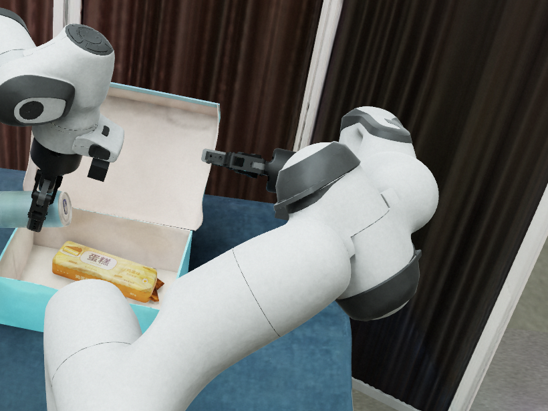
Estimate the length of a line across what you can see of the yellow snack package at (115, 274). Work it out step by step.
True size ≈ 18.6 cm
Edges: (55, 255), (158, 288)
Apparent size = sqrt((158 - 55)^2 + (288 - 255)^2) = 108 px
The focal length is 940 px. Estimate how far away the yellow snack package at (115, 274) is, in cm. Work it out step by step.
Distance from the camera = focal length * true size / apparent size = 940 * 18.6 / 108 = 161.9 cm
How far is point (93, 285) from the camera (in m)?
1.070
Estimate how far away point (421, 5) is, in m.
1.805
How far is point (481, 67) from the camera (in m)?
1.808
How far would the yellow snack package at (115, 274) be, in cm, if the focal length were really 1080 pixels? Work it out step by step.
Distance from the camera = focal length * true size / apparent size = 1080 * 18.6 / 108 = 186.0 cm
